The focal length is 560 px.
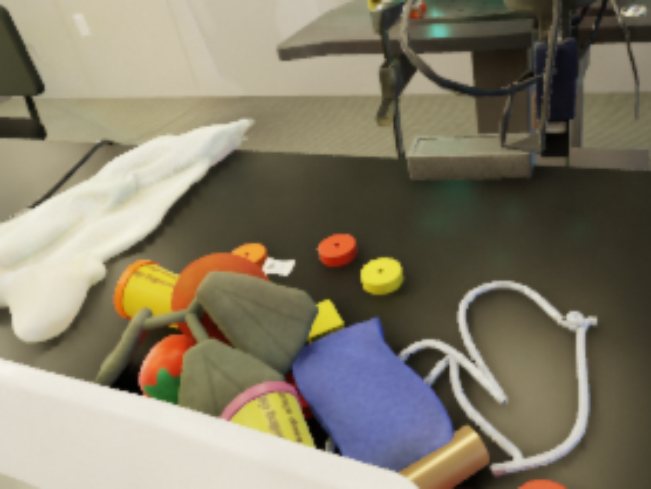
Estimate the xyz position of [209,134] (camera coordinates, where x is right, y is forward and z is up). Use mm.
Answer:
(-143, 709, 140)

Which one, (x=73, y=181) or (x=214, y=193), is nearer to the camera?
(x=214, y=193)

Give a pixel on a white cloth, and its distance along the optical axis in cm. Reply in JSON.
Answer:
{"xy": [94, 223], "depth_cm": 62.2}

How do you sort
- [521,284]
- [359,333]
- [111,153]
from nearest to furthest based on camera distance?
[359,333], [521,284], [111,153]

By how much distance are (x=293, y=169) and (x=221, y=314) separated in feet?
1.07

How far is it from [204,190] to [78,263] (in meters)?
0.17

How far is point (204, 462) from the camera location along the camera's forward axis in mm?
260

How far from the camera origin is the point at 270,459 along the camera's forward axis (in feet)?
0.78

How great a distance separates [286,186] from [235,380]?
0.32 m

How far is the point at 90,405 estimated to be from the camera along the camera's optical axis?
0.932ft

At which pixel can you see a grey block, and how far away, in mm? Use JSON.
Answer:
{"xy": [462, 155], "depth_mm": 554}

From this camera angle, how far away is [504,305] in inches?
16.25

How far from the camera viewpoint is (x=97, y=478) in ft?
1.05

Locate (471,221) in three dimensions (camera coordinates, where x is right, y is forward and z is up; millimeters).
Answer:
(136, 508, 23)

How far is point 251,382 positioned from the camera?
36.7 centimetres

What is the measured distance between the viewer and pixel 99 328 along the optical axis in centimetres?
50.3

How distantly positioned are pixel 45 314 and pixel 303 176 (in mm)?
294

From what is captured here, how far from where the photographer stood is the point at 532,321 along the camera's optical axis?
394mm

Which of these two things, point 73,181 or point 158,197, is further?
point 73,181

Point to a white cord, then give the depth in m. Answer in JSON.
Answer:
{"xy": [476, 370], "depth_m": 0.359}
